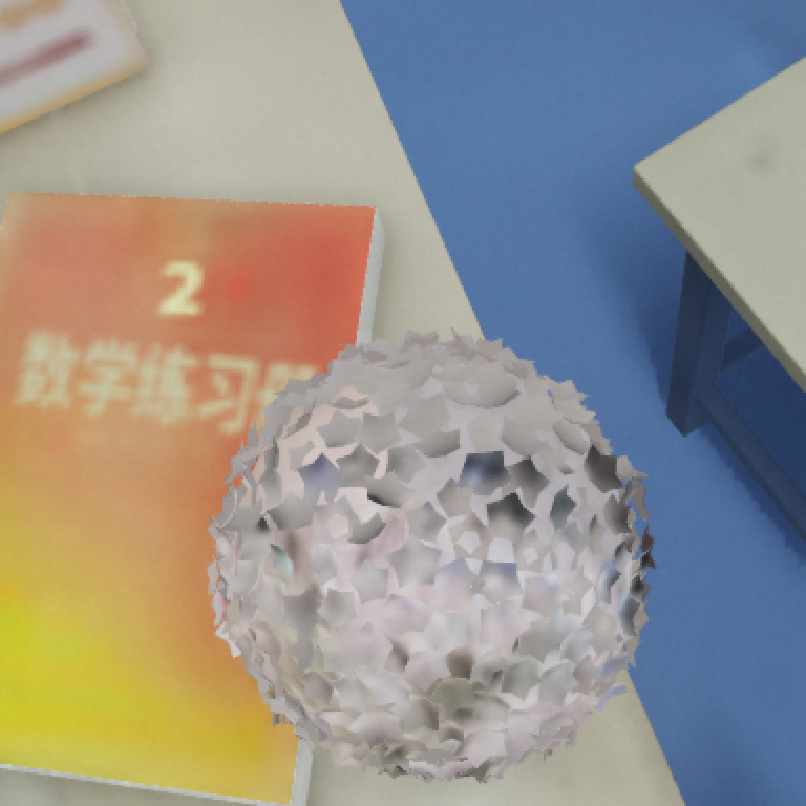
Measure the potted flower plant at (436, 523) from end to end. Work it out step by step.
Physical span: about 12.5 cm
Edge pixels: (387, 772), (473, 340)
Span in pixels = sqrt((473 - 387)^2 + (772 - 340)^2) = 440 px
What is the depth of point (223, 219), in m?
0.576
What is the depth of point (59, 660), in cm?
52.8
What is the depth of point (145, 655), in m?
0.522
